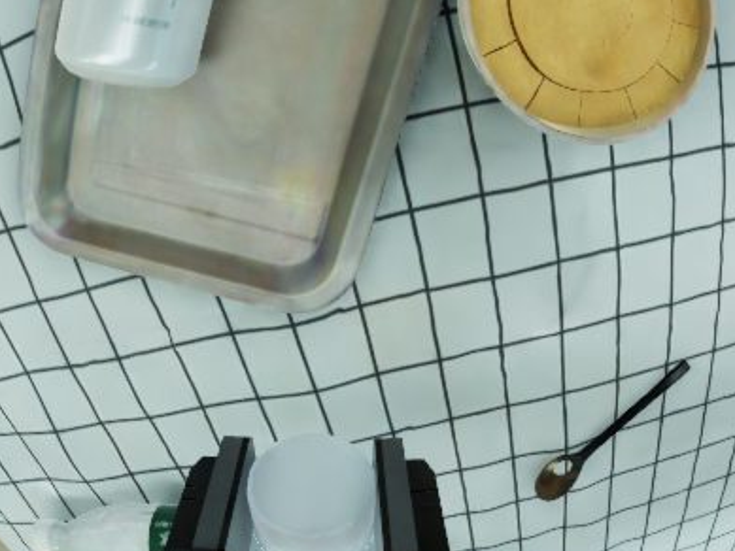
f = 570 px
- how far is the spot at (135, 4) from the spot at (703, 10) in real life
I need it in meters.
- 0.234 m.
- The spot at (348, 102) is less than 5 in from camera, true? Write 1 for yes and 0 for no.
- 0
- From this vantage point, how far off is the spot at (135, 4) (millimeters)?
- 178 mm.
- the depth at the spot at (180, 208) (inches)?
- 10.9 in.
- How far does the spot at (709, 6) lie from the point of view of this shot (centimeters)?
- 19.4 cm.
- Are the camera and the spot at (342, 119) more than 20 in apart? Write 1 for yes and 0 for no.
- 0
